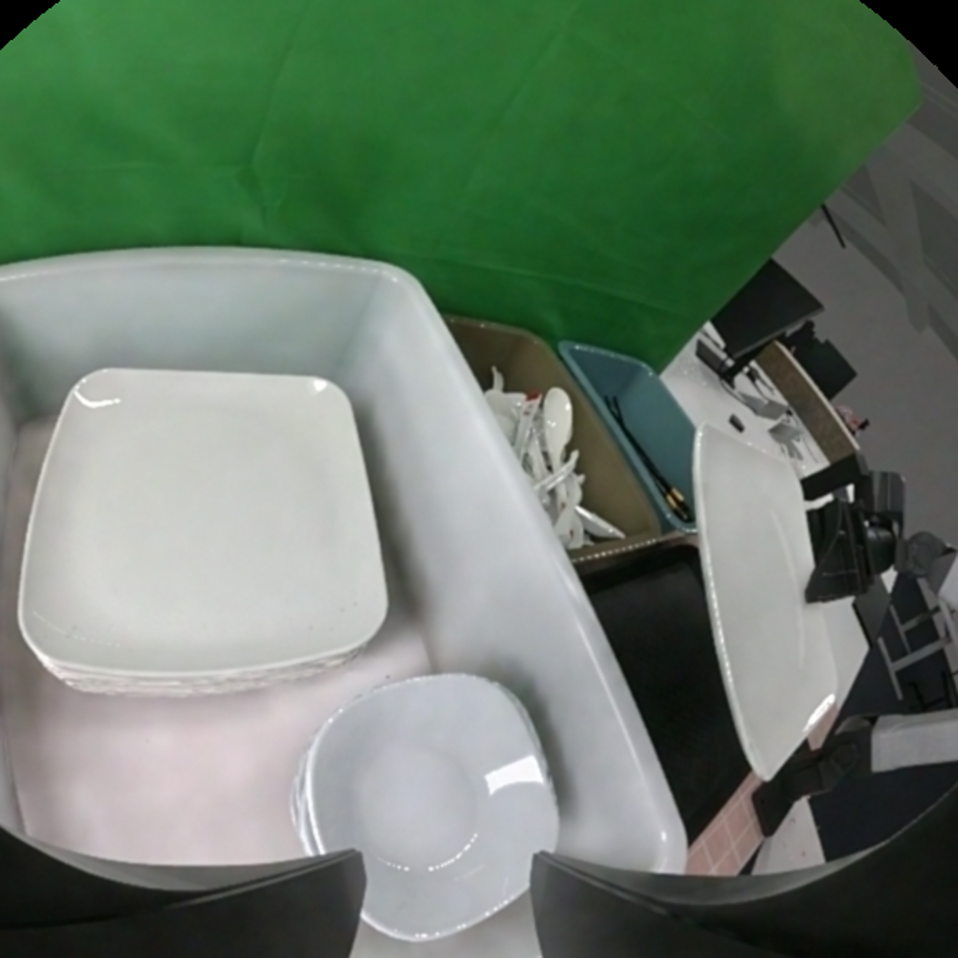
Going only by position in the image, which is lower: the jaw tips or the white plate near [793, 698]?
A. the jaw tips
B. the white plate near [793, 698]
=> A.
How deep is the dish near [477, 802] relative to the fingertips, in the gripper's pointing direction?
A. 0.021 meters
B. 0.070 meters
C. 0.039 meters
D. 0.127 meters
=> D.
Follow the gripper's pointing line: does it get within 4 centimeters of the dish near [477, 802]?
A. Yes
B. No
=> B.
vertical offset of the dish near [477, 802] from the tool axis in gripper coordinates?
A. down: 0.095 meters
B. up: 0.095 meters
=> A.
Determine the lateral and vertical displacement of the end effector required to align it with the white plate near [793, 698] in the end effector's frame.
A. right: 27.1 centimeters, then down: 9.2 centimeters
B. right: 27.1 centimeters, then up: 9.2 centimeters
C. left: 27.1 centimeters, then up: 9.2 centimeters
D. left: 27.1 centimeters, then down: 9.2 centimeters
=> A.
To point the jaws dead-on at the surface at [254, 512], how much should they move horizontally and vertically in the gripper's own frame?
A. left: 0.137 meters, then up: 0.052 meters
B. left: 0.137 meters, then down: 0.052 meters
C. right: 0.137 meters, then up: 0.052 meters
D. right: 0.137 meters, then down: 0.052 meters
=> A.
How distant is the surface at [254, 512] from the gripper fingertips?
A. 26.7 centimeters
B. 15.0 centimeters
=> A.
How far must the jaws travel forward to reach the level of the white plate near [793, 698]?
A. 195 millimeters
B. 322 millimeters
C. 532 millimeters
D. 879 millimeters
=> A.
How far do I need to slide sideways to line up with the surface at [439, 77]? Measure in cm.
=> Left: 1.3 centimeters.
